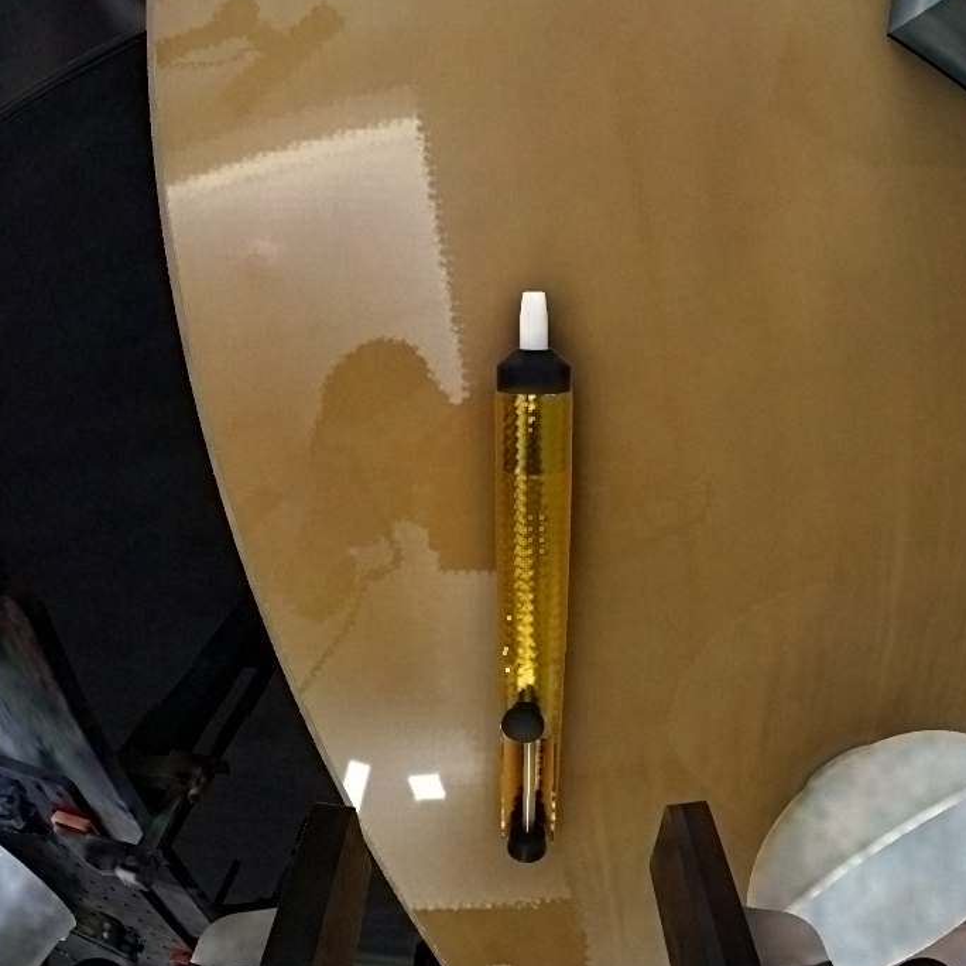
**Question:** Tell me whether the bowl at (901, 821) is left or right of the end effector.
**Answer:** right

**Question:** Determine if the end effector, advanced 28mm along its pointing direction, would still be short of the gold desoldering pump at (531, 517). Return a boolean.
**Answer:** True

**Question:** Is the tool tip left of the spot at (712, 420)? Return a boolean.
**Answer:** True

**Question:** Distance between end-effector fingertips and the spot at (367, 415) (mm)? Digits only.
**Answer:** 105

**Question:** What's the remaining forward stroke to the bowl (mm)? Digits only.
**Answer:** 9

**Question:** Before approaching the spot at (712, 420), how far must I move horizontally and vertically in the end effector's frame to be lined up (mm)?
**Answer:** right 55, up 63

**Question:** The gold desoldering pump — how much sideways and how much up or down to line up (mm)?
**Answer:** right 5, up 43

